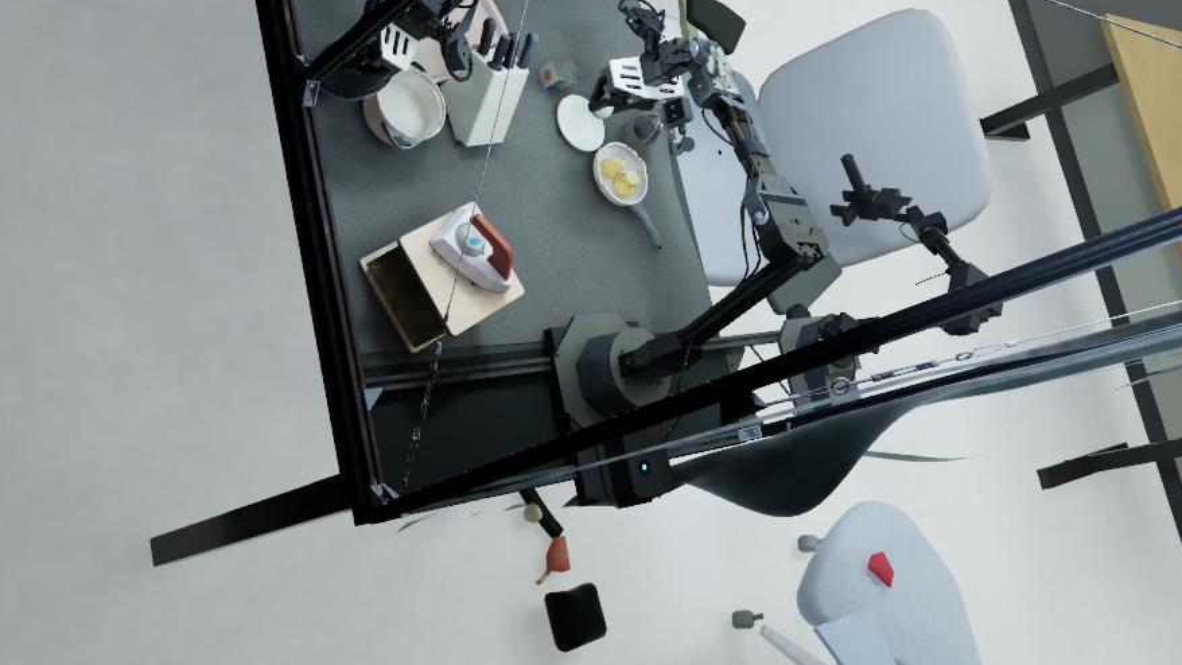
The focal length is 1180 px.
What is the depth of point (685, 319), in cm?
204.0
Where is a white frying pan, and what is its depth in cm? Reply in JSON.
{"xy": [629, 160], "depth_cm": 204.5}
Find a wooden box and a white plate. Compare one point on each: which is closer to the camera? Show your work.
Wooden box: at (420, 298), depth ≈ 159.4 cm
White plate: at (570, 113), depth ≈ 200.4 cm
Comparison: 159.4 < 200.4
Closer: wooden box
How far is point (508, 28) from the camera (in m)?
1.973
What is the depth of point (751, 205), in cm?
156.8
